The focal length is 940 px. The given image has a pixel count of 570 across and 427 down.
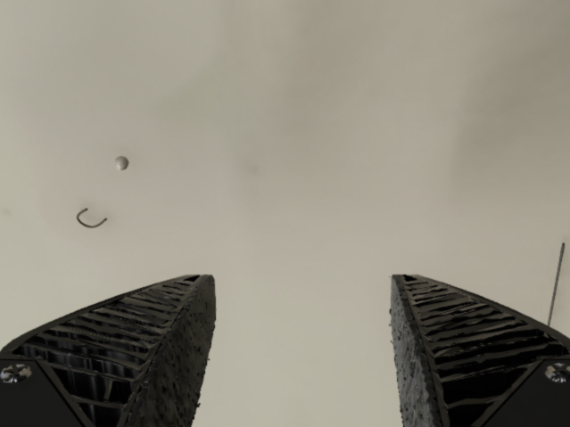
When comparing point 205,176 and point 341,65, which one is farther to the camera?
point 205,176

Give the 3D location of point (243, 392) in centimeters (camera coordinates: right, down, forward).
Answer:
(-1.3, 5.5, 29.3)

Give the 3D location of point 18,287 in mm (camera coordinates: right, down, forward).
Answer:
(-75, 21, 271)

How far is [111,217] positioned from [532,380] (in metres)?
0.136

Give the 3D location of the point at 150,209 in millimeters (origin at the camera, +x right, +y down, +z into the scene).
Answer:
(-34, -1, 244)

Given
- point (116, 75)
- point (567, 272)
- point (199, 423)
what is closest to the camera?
point (116, 75)

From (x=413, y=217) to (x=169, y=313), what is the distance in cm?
8.5

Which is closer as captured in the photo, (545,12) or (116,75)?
(545,12)

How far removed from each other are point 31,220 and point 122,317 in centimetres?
9.2

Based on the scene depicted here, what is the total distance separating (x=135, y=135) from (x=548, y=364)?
0.120m

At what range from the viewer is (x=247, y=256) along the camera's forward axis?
0.827 ft

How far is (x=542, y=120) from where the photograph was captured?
212mm

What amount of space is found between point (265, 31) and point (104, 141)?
0.170 ft

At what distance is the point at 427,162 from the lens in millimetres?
224

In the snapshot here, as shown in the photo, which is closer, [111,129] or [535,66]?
[535,66]

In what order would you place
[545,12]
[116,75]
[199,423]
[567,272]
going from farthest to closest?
[199,423]
[567,272]
[116,75]
[545,12]

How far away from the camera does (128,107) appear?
8.79 inches

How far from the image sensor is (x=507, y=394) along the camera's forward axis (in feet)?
0.459

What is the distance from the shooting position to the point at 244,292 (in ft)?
0.859

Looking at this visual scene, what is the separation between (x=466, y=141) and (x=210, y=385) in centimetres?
12.1

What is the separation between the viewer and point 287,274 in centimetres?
25.5

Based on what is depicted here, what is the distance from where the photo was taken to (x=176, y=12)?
0.204 m

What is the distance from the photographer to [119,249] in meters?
0.256
